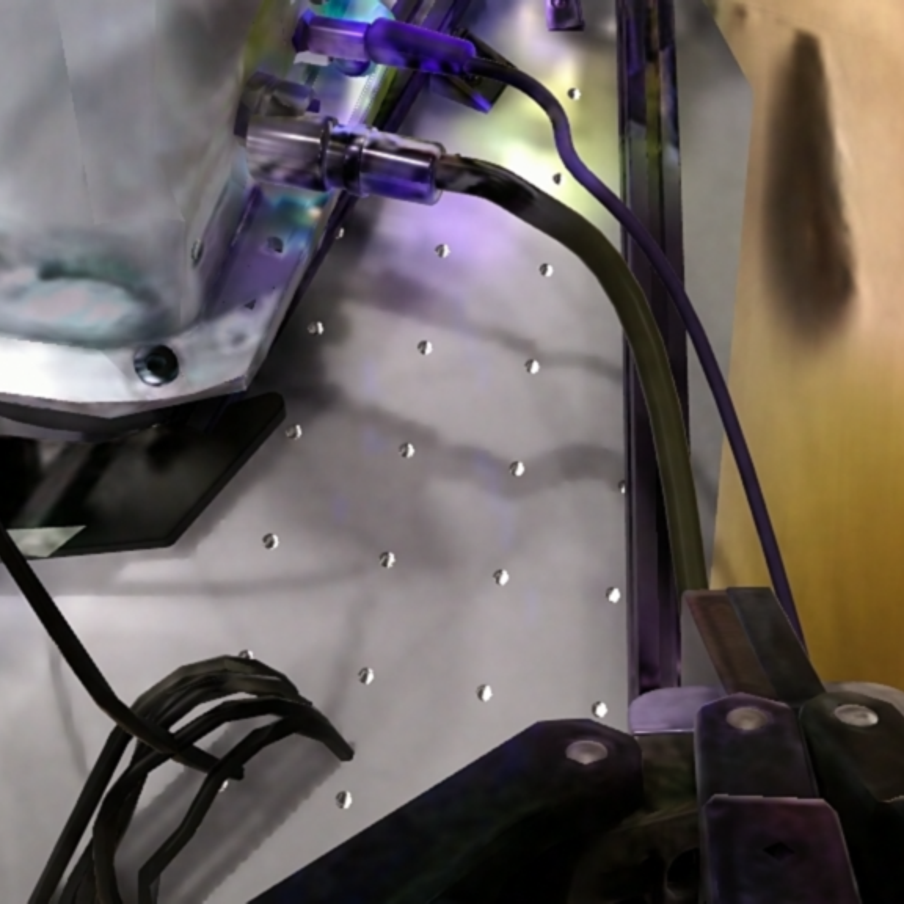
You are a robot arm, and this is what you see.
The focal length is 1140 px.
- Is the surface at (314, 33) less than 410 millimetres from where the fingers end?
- Yes.
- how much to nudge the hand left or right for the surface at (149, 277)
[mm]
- 137 millimetres to the left.
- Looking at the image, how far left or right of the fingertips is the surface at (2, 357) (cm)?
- 19.0 centimetres to the left.
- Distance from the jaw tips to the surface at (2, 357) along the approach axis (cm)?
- 19.6 centimetres.
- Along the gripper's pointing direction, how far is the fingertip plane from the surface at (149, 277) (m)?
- 0.180 metres.
